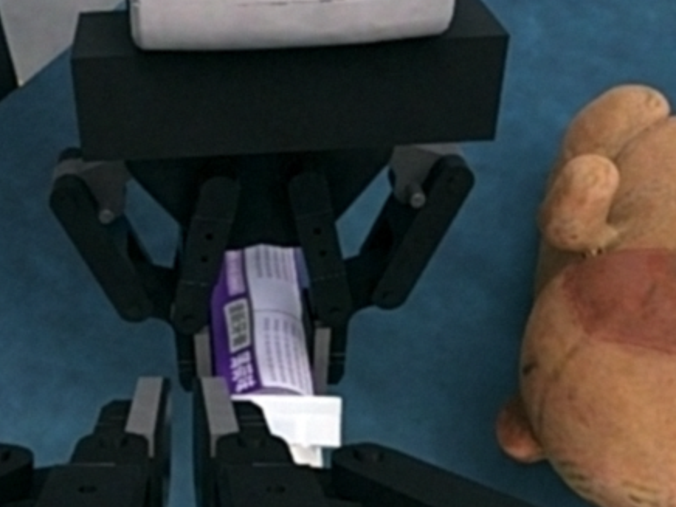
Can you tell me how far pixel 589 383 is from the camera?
343 mm

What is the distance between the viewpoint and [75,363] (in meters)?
0.454

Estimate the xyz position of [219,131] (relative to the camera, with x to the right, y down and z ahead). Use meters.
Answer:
(-0.025, -0.026, 0.192)

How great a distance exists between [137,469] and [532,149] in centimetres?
45.5

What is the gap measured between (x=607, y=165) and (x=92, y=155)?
0.848 ft

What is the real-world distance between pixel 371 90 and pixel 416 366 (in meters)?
0.299

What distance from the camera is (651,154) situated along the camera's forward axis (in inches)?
16.79

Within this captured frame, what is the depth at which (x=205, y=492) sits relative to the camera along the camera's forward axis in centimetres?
16.2

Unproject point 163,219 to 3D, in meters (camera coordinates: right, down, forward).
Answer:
(-0.097, -0.019, 0.500)

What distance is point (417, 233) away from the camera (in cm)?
30.1

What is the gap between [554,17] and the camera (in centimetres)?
60.7

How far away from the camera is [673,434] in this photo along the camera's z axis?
333mm

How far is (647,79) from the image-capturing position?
1.928 ft

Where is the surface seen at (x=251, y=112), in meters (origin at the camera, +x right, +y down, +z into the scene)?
(-0.018, -0.030, 0.191)

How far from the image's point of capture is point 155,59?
0.180 metres

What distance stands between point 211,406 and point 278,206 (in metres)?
0.121
